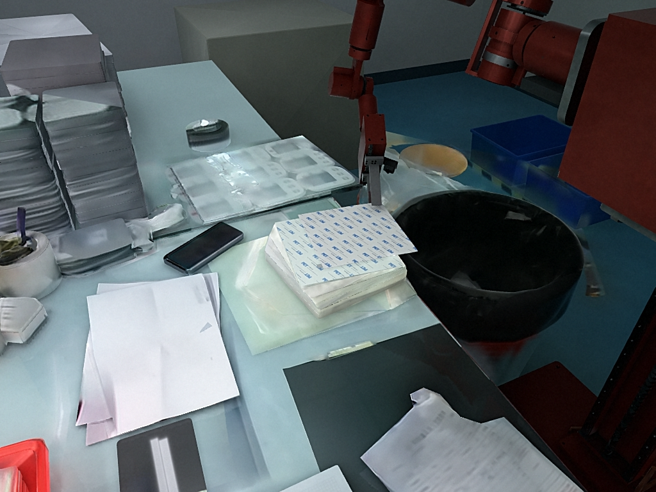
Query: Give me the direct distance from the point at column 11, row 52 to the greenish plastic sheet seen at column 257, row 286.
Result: Roughly 79.3 cm.
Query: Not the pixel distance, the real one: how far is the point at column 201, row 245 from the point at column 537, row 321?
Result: Roughly 83.8 cm.
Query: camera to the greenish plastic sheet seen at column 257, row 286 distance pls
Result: Roughly 93.0 cm.
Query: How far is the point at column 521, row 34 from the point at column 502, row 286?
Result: Roughly 101.7 cm.
